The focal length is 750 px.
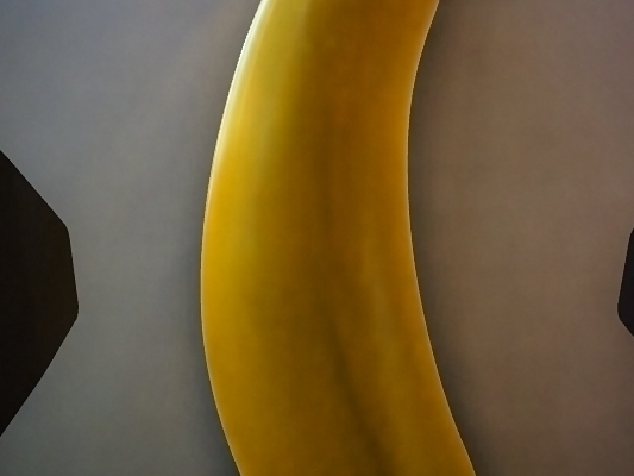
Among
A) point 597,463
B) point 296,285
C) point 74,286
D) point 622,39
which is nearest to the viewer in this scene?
point 74,286

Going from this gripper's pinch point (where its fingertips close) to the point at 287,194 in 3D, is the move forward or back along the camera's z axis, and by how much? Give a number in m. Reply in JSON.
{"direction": "forward", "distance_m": 0.026}

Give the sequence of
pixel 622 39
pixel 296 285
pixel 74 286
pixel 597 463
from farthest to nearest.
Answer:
pixel 622 39 → pixel 597 463 → pixel 296 285 → pixel 74 286

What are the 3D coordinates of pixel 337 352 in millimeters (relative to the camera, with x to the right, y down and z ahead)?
(3, 16, 107)

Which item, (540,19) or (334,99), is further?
(540,19)

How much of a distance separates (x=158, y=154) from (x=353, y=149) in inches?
2.48

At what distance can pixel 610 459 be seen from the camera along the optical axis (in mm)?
139

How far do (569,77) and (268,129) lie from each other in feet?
0.294

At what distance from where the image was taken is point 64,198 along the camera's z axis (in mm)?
164

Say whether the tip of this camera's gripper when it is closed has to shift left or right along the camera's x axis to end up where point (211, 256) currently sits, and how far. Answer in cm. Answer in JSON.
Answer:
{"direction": "left", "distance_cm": 2.1}

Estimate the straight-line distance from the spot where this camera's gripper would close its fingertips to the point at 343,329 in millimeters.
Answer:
21

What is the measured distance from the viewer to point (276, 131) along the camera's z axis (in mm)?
122

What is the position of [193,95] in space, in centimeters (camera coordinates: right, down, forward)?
(-2.9, -3.3, 17.6)

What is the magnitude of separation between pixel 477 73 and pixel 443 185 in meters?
0.032

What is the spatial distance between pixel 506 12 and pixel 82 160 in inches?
4.27

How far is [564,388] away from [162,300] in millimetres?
81

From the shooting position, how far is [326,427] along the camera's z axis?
0.105m

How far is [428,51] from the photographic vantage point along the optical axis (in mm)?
182

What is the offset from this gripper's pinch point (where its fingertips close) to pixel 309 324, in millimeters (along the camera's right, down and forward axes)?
(-5, 9, 18)

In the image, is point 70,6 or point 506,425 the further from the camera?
point 70,6

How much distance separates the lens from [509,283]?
6.09 inches

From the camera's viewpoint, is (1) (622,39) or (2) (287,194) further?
(1) (622,39)

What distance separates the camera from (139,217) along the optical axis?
0.162 meters

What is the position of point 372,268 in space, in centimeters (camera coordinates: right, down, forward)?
(0.9, 0.5, 11.5)

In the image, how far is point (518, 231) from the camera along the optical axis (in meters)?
0.160

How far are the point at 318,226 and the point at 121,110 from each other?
8.1cm

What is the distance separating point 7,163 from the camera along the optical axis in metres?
0.070
